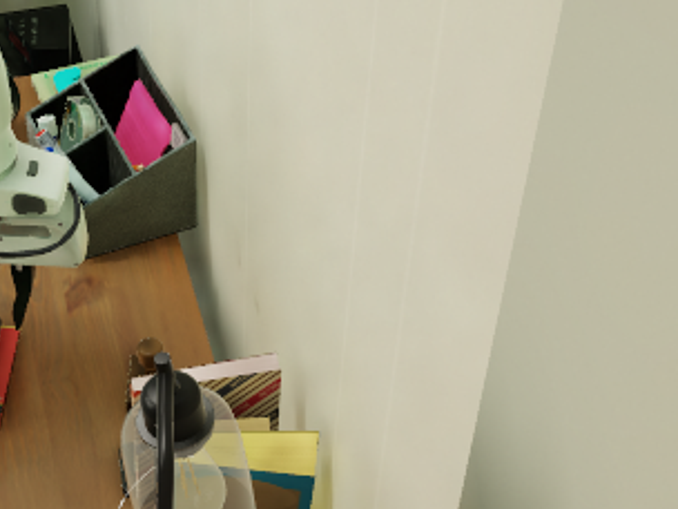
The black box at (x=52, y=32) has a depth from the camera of 2.33 metres.
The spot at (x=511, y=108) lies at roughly 0.72 metres from the camera.
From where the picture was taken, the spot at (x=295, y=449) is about 1.24 metres away.
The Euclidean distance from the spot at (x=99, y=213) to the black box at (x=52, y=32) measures 0.79 metres.
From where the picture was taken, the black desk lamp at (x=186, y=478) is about 1.07 metres away.
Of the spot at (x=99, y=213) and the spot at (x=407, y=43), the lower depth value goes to the spot at (x=407, y=43).
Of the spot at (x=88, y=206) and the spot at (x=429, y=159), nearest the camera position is the spot at (x=429, y=159).
